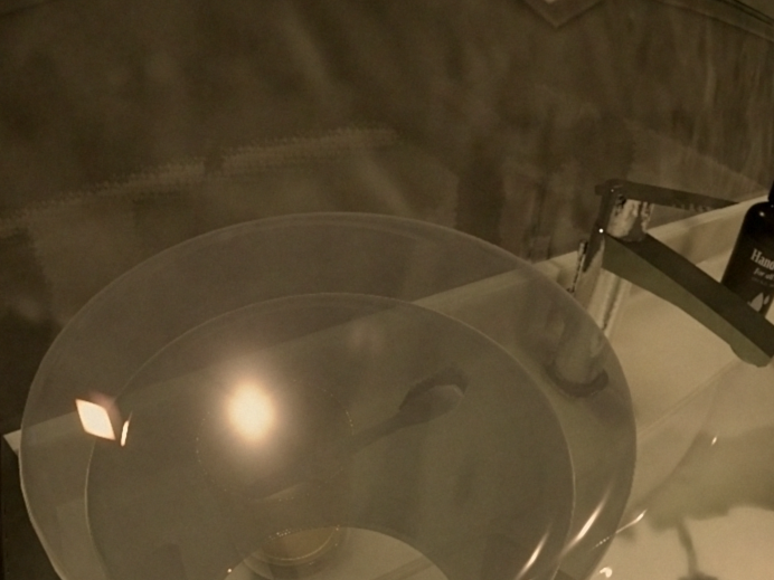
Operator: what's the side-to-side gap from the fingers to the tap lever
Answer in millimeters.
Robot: 184 millimeters to the right.
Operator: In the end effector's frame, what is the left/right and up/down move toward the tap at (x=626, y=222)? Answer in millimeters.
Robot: 178 millimeters to the right / 62 millimeters up.
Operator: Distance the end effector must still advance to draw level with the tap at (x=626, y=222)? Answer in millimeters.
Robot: About 191 millimeters.
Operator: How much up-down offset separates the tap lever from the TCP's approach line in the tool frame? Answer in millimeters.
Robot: 81 millimeters up.
